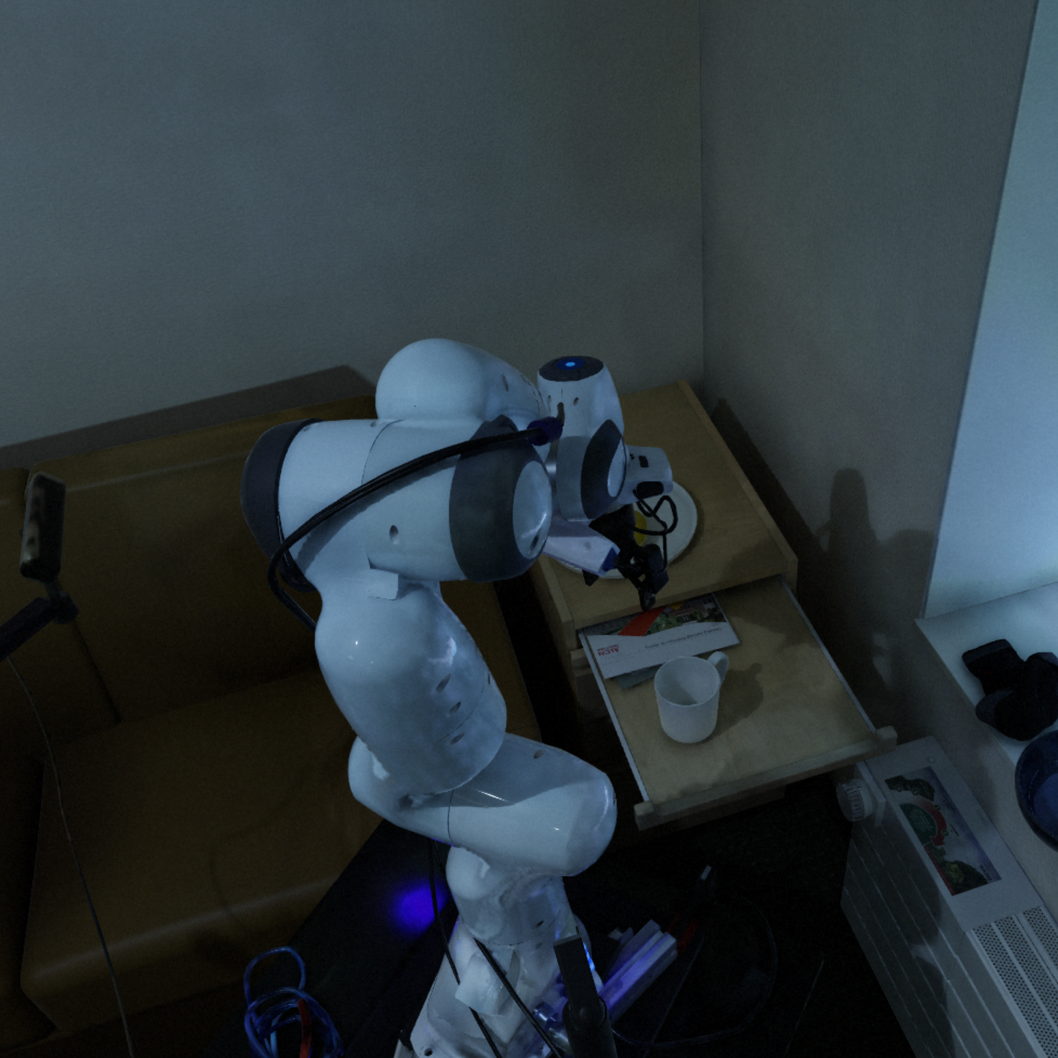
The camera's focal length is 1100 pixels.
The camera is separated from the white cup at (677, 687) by 1.6m.
